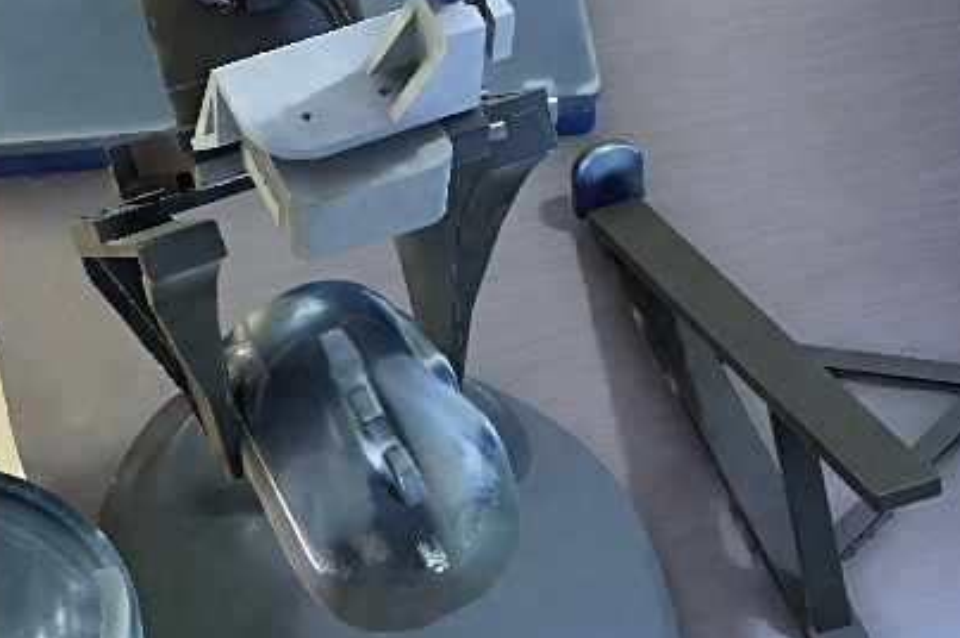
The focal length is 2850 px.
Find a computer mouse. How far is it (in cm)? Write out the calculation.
Pixel: (434, 486)
Endpoints: (262, 506), (470, 402)
Apparent size = √((470 − 262)² + (506 − 402)²) = 233 px
Real size ≈ 6.5 cm
Distance from the camera = focal length × real size ÷ apparent size = 2850 × 6.5 ÷ 233 = 79.5 cm
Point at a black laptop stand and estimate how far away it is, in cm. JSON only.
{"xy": [680, 296], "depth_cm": 89.9}
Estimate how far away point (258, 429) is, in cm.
80.0
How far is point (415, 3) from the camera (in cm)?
66.6
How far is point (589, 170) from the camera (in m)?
0.96
